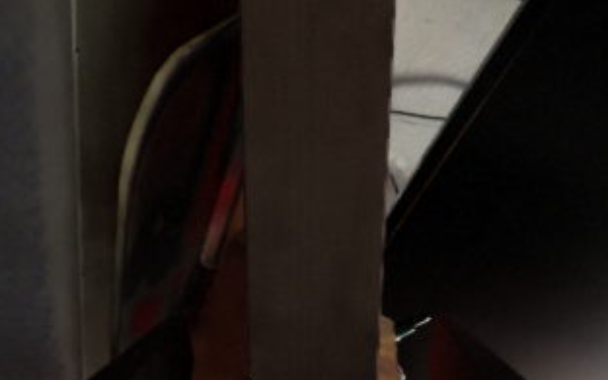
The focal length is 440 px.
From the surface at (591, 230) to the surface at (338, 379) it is 0.387 m.
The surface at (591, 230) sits 0.371 m from the camera.
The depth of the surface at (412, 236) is 0.427 m.
